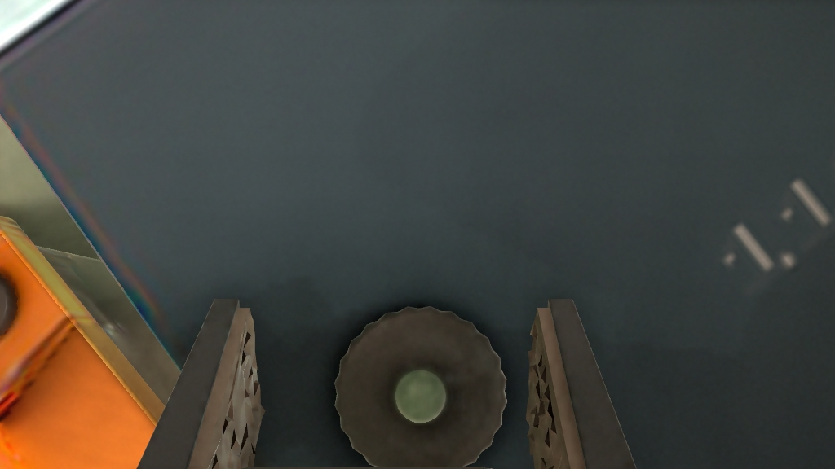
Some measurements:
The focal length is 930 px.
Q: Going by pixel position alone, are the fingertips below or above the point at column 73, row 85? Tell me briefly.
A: The fingertips appear below the point at column 73, row 85 in the photo.
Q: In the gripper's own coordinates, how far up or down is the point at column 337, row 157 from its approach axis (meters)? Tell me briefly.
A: You'd move 0.015 m up.
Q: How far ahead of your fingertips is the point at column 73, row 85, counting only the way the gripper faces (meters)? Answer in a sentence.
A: The fingertips would draw level with the point at column 73, row 85 after a forward move of 0.064 m.
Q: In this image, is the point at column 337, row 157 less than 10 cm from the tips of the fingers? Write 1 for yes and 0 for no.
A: 1
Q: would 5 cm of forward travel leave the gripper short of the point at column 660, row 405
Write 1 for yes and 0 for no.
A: 0
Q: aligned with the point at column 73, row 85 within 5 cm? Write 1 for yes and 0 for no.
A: 0
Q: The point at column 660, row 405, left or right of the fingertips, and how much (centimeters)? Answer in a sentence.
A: In the left-right direction, the point at column 660, row 405 is displaced from the claw by 5.5 cm right.
